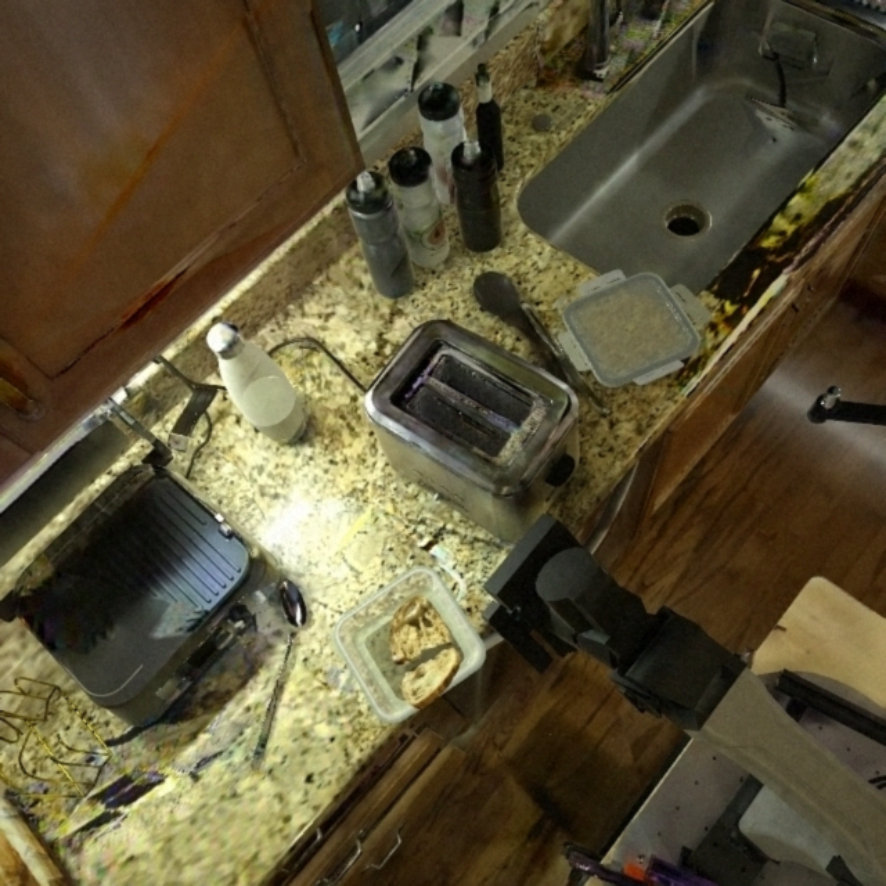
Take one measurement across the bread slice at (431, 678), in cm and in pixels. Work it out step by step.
Actual size ≈ 8.5 cm
Opposite edges: (404, 697), (459, 660)
Size in the image = sqrt((459 - 404)^2 + (697 - 660)^2) = 66 px
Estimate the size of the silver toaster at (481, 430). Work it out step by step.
Actual size ≈ 29.0 cm
Opposite edges: (380, 371), (568, 481)
Size in the image = sqrt((568 - 380)^2 + (481 - 371)^2) = 218 px
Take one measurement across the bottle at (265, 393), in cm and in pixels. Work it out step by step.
Actual size ≈ 8.2 cm
Opposite edges: (241, 411), (287, 379)
Size in the image = sqrt((287 - 241)^2 + (411 - 379)^2) = 56 px
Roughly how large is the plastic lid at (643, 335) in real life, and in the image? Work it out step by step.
Actual size ≈ 19.4 cm
Opposite edges: (581, 297), (683, 359)
Size in the image = sqrt((683 - 581)^2 + (359 - 297)^2) = 119 px
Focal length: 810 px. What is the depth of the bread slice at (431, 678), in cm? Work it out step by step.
Depth = focal length * actual size / size in the image = 810 * 8.5 / 66 = 104.3 cm
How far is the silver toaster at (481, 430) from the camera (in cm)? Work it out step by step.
Depth = focal length * actual size / size in the image = 810 * 29.0 / 218 = 107.8 cm
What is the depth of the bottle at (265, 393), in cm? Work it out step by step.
Depth = focal length * actual size / size in the image = 810 * 8.2 / 56 = 118.6 cm
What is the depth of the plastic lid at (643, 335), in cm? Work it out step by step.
Depth = focal length * actual size / size in the image = 810 * 19.4 / 119 = 132.1 cm
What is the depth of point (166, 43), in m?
0.610
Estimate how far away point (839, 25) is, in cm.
153.9
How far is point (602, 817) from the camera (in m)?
1.829
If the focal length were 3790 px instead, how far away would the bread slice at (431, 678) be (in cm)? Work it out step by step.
Depth = focal length * actual size / size in the image = 3790 * 8.5 / 66 = 488.1 cm
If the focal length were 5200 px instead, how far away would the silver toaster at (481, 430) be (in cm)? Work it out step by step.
Depth = focal length * actual size / size in the image = 5200 * 29.0 / 218 = 691.7 cm
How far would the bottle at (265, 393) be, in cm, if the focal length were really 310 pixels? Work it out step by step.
Depth = focal length * actual size / size in the image = 310 * 8.2 / 56 = 45.4 cm
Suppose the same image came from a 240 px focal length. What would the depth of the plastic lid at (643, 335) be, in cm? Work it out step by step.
Depth = focal length * actual size / size in the image = 240 * 19.4 / 119 = 39.1 cm
